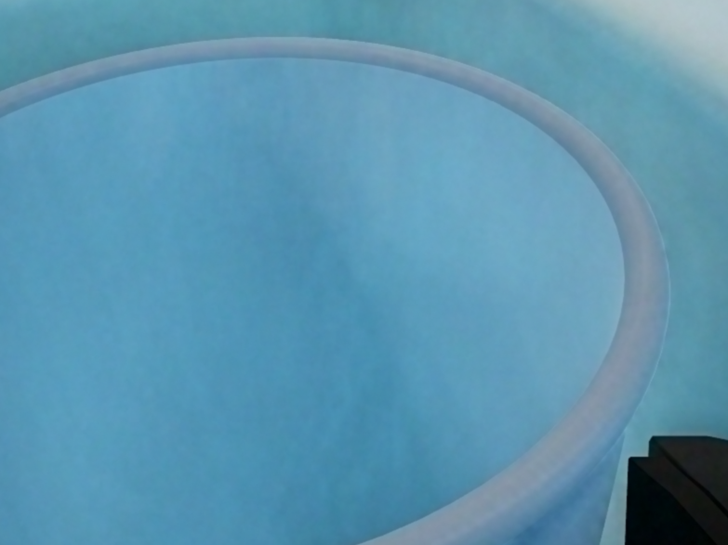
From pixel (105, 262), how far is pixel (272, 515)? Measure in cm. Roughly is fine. 4 centimetres
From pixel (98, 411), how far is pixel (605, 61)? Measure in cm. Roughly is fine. 7 centimetres
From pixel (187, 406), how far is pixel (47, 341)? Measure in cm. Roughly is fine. 2 centimetres
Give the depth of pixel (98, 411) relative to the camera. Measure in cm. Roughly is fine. 8 centimetres
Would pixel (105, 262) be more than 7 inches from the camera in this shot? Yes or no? No
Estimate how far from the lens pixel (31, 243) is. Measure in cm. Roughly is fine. 7 centimetres
